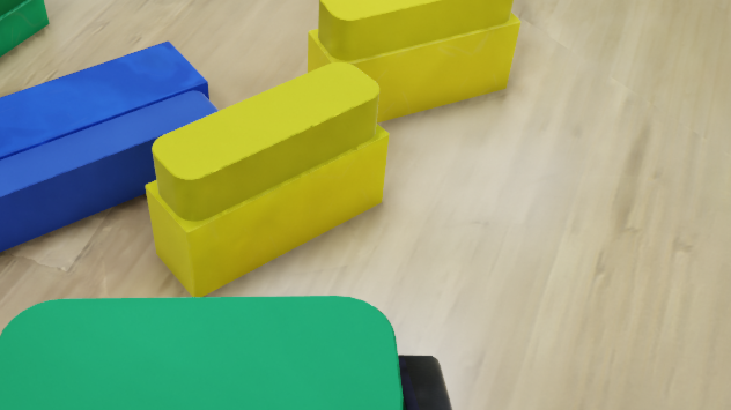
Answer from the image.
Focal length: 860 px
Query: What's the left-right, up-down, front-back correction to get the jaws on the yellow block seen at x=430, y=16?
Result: Right 3.0 in, then up 2.3 in, then forward 10.0 in
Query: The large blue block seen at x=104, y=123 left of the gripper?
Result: Yes
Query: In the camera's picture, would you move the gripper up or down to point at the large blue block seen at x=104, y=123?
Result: Up
